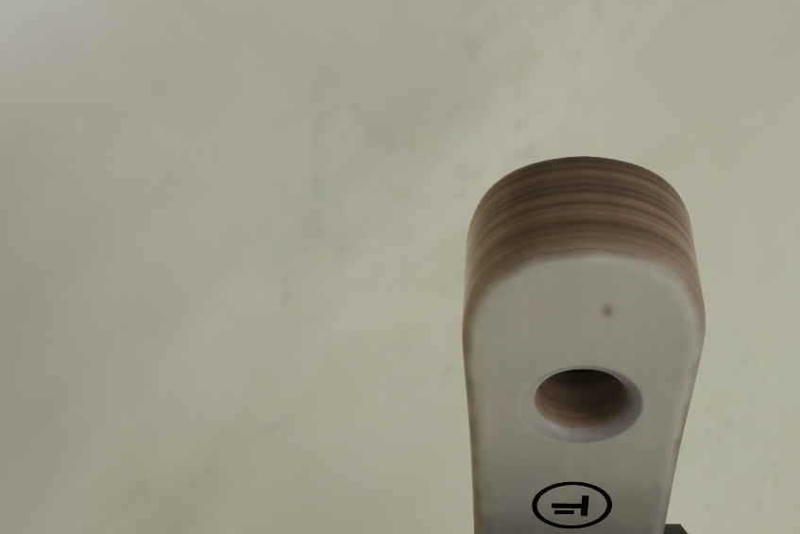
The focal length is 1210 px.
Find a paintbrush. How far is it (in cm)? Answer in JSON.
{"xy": [611, 260], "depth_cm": 11.6}
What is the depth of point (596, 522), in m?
0.144
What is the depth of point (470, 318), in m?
0.122
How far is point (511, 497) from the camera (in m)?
0.141
